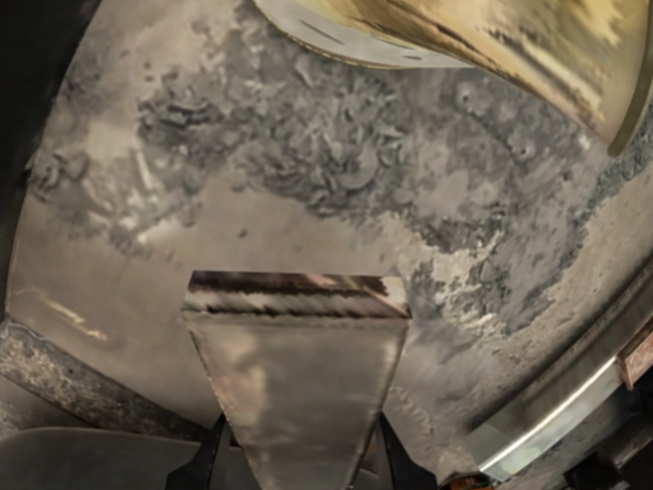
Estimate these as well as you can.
* **side shift to align with the long metal beam near (647, 326):** Right 34 cm
* **the long metal beam near (647, 326) distance along gripper axis:** 13 cm
